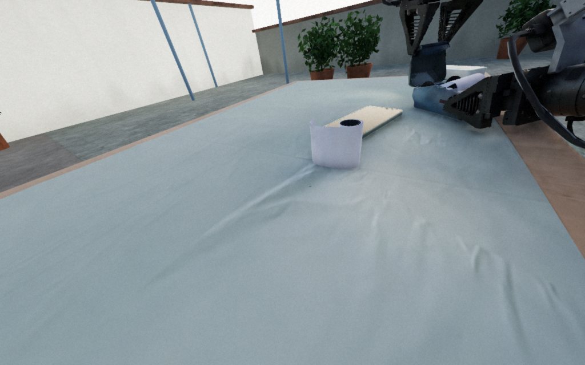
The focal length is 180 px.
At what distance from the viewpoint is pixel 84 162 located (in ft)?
1.243

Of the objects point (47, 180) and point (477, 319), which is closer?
point (477, 319)

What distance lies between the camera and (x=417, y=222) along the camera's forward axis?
0.160 metres

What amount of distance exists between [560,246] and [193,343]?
0.254 m

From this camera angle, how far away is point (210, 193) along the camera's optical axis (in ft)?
0.763

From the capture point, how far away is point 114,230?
198mm

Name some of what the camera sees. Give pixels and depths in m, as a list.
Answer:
- white paper roll (343,140): 0.219 m
- gray portable printer (428,63): 0.387 m

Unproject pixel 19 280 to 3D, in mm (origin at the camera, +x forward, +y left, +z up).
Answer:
(161, 240, -86)

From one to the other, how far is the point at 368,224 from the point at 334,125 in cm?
22.8

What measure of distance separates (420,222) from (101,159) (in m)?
0.555

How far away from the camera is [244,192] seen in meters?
0.225

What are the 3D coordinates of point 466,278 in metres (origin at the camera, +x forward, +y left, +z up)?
(0.120, -0.114, -0.063)

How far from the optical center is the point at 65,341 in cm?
11.9

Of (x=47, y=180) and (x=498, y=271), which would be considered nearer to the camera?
(x=498, y=271)

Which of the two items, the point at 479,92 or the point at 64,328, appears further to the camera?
the point at 479,92

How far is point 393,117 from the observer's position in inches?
13.41

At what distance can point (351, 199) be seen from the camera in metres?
0.193

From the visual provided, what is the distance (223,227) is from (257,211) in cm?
3.7
